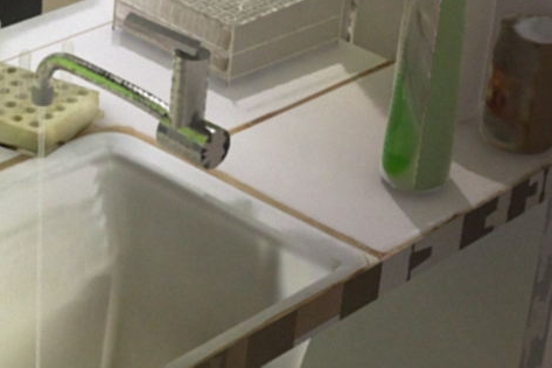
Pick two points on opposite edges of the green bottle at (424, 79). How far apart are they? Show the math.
Physical size: about 6.2 cm
Opposite edges: (395, 75), (459, 84)
Size in the image = sqrt((459 - 395)^2 + (84 - 75)^2) = 65 px
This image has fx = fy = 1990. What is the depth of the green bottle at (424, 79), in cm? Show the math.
Depth = focal length * physical size / size in the image = 1990 * 6.2 / 65 = 189.8 cm
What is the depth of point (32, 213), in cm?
185.5
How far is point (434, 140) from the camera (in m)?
1.900
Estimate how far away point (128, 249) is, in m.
1.924
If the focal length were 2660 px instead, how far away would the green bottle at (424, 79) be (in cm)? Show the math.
Depth = focal length * physical size / size in the image = 2660 * 6.2 / 65 = 253.7 cm
